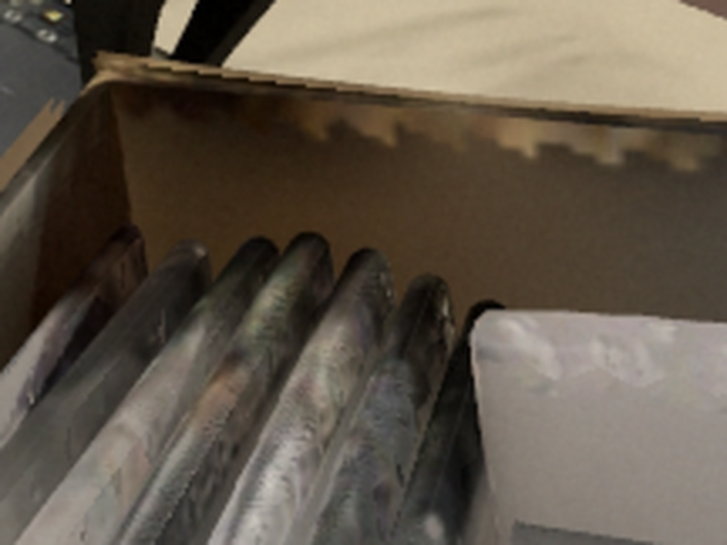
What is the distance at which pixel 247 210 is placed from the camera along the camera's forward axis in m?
0.324

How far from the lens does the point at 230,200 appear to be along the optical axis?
324 millimetres

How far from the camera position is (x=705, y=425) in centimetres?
24.7

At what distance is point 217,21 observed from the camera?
0.411 m

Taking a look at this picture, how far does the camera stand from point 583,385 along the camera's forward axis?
24.9cm

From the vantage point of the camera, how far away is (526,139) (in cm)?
30.0

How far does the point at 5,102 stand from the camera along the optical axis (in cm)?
44.6

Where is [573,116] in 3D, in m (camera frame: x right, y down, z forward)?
(0.032, -0.024, 0.297)

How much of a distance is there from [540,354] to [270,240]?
0.076 metres

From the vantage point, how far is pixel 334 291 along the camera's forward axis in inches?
11.99

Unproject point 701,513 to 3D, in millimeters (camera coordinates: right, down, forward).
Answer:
(43, 31, 258)

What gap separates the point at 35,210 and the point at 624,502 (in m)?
0.100

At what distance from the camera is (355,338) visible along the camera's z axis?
0.297m

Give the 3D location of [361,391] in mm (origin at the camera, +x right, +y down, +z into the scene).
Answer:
(0, 18, 298)
